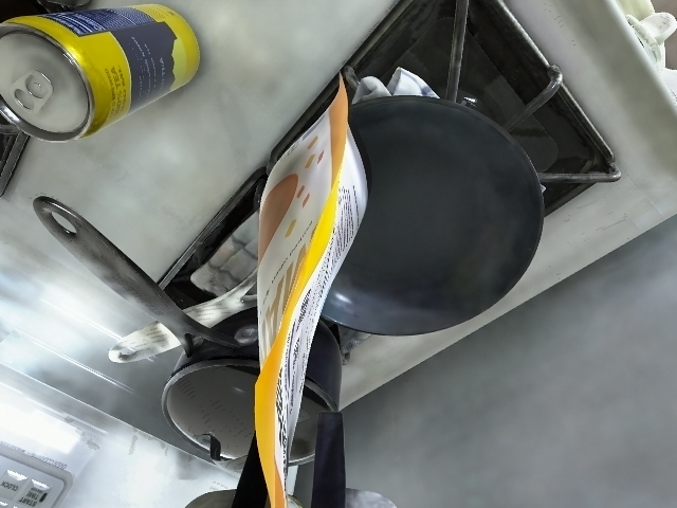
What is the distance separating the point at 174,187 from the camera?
381mm

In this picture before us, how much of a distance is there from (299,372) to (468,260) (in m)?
0.263

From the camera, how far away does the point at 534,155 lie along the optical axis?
362mm

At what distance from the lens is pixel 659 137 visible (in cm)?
32.1

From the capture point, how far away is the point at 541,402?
372mm

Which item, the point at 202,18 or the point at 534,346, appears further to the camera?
the point at 534,346

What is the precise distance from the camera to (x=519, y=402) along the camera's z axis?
388 millimetres

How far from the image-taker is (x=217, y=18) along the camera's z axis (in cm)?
29.8

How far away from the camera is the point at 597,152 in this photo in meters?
0.336

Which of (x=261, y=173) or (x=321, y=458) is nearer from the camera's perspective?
(x=321, y=458)

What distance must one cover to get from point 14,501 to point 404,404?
0.393m

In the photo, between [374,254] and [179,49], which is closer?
[179,49]

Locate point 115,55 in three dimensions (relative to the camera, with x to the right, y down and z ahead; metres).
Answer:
(-0.116, -0.104, 0.207)

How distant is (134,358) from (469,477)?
33.2 centimetres

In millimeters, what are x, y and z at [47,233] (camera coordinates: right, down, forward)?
(-310, -22, 422)

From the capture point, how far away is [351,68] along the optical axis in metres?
0.305

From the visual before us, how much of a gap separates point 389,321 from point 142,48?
0.276 meters
